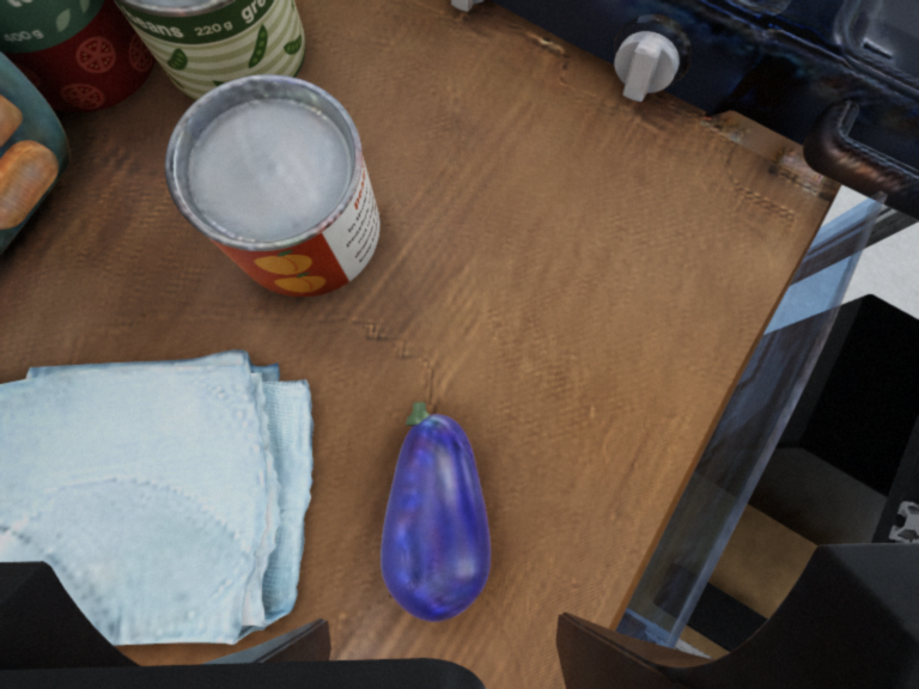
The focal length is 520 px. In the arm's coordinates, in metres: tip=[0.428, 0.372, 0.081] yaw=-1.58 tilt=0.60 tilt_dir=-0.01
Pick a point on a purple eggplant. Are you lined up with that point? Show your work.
Purple eggplant: at (420, 507)
Where the gripper would land, going straight down: (444, 606)
Gap right in the image ≈ -0.007 m
Gap up in the image ≈ 0.031 m
Image right, in the arm's axes = (cos(yaw), sin(yaw)) = (cos(-1.58), sin(-1.58)) = (-0.009, -1.000)
Image up, in the arm's axes = (-sin(yaw), cos(yaw)) = (1.000, -0.009)
Move = gap right × image right + gap up × image up = -0.007 × (-0.009, -1.000) + 0.031 × (1.000, -0.009) = (0.031, 0.007) m
Target = tip + move = (0.428, 0.372) + (0.031, 0.007) = (0.459, 0.379) m
Distance to move = √(0.031² + 0.007²) = 0.032 m
Lined up (within 0.02 m)? 0.032 ≥ 0.02, so no
